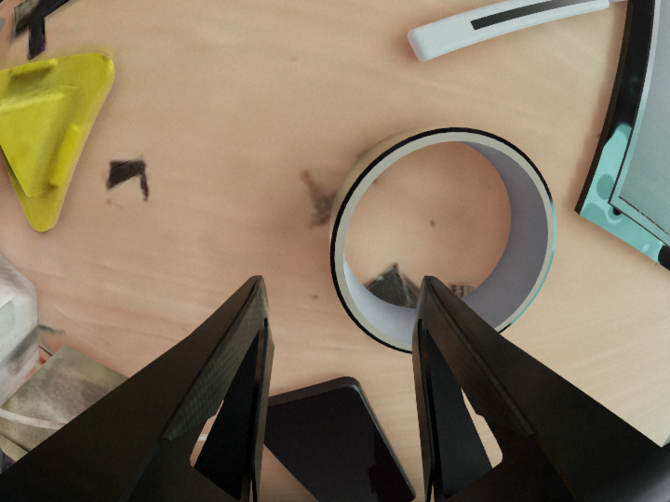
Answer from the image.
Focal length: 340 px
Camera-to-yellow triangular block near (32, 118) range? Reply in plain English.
The yellow triangular block near (32, 118) sits about 94 mm away.
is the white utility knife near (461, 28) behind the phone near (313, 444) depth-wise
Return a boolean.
False
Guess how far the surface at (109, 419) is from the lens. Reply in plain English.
Looks like 36 mm.
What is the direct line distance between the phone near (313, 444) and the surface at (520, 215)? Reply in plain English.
Estimated: 164 mm.
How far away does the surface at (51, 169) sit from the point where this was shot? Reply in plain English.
Somewhere near 114 mm.
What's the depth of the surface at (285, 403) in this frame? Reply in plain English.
Somewhere near 162 mm.
